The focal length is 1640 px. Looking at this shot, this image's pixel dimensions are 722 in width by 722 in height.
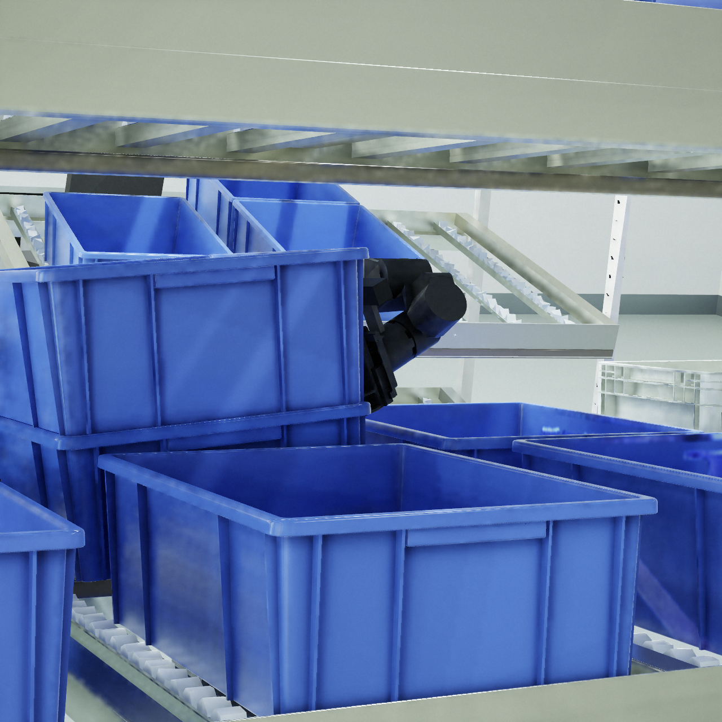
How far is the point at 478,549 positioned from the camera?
53.86 inches

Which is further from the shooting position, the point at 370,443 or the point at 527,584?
the point at 370,443

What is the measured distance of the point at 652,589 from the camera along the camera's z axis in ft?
5.586

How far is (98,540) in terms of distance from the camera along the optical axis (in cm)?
173.8

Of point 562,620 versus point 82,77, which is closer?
point 82,77

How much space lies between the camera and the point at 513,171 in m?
2.394

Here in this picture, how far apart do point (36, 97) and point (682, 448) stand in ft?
3.787

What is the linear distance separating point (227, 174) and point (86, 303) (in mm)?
502

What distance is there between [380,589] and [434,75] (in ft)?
1.365

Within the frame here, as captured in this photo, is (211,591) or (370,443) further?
(370,443)

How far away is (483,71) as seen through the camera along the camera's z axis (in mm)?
1233

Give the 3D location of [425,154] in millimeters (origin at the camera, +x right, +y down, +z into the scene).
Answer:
(91, -294, 2330)

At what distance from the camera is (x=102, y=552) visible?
1735 mm

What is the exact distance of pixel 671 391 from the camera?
242.7cm

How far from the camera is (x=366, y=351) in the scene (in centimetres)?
198.2

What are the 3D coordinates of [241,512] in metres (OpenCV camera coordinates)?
(-0.098, 0.124, 1.338)

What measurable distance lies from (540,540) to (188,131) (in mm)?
739
